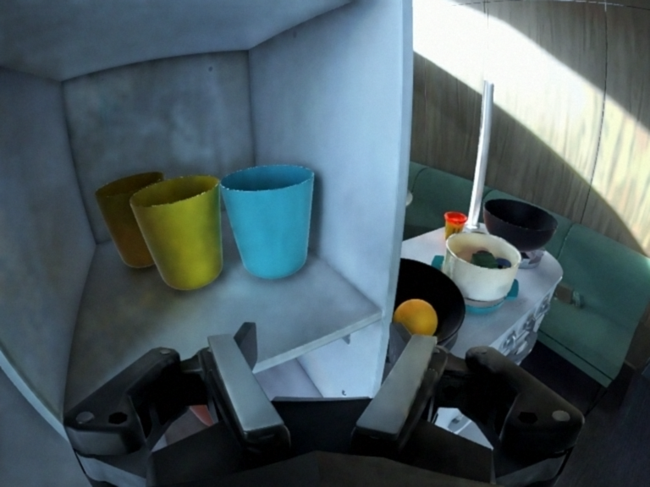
depth of the blue cup @ (280, 202)
Tell me briefly. Answer: It's 21.7 cm away.
Determine the distance from the blue cup @ (280, 202) to the yellow cup @ (174, 217). Tell me briefly. Answer: They're about 7.7 cm apart.
Report the depth value at the yellow cup @ (174, 217). Tell me briefly. Answer: Somewhere near 20.2 cm.
Camera-to-cream pot @ (493, 285) range? Tell me briefly. Answer: Depth: 39.6 cm.
how about the black bowl @ (531, 225), is it farther than 30 cm from the camera Answer: Yes
Judging by depth only, is the teal ring @ (515, 284) nearer to the viewer than pixel (114, 355)? Answer: No
